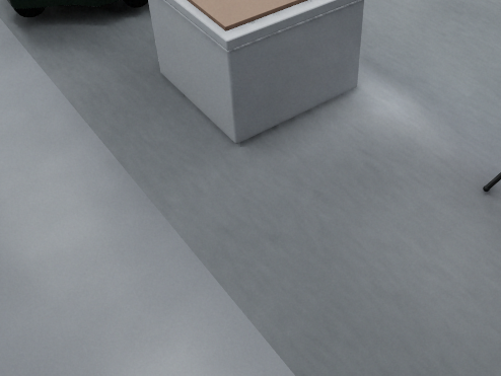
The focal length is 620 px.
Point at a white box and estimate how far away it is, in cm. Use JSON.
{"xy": [308, 53], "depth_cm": 226.5}
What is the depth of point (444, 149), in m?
2.296
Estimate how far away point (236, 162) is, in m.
2.220
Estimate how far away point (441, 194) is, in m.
2.125
